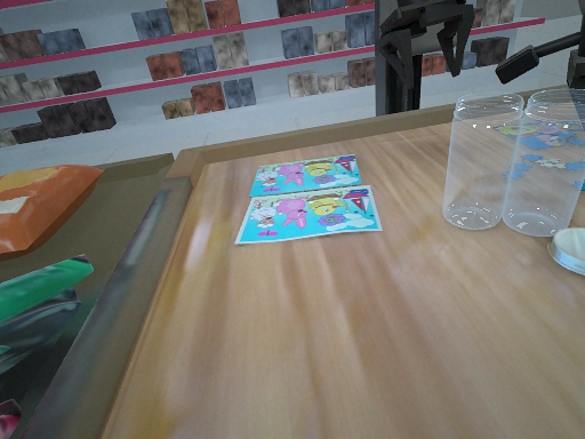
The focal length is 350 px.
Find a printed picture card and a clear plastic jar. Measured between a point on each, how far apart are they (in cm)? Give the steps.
Printed picture card: at (357, 206), depth ~ 40.7 cm
Clear plastic jar: at (485, 132), depth ~ 28.8 cm
Gap in the image plane ~ 10.2 cm
Depth gap = 40.7 - 28.8 = 11.9 cm
Straight-line distance = sqrt(gap in the image plane**2 + depth gap**2) = sqrt(10.2**2 + 11.9**2) = 15.7 cm
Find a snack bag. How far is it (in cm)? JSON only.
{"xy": [21, 193], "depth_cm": 43.4}
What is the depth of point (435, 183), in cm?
43.2
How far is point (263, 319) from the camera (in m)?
0.283
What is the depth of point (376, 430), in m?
0.200
